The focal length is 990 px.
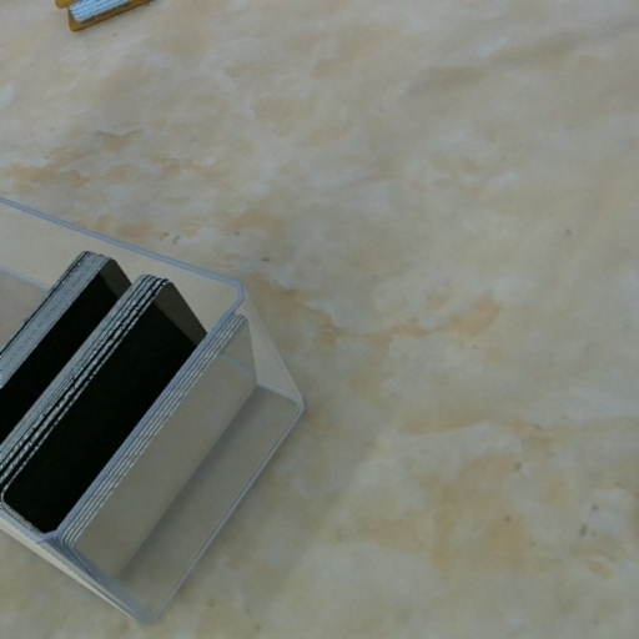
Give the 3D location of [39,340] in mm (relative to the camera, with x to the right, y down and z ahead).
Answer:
(-91, 7, 320)

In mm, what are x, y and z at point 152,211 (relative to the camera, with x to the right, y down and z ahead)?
(-73, -47, 432)

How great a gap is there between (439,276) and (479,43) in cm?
13.1

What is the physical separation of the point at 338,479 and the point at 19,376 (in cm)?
10.8

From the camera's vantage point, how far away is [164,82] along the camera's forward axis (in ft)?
1.604

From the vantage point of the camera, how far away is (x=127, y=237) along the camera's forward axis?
42.6 centimetres

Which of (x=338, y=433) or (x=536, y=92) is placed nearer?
(x=338, y=433)

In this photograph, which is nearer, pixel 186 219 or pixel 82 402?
pixel 82 402

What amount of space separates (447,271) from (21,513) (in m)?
0.168

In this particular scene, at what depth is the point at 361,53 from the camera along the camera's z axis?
45.5 cm

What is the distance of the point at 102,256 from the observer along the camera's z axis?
1.104 ft

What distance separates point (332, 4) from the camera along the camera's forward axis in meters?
0.486

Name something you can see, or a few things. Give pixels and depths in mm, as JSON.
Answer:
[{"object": "clear plastic box", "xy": [186, 443], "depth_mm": 292}]

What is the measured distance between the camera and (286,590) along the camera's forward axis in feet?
0.994

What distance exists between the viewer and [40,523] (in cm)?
30.3

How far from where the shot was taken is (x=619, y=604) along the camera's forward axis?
0.887ft

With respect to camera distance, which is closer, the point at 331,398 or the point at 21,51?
the point at 331,398

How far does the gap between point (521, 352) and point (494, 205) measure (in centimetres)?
6.9
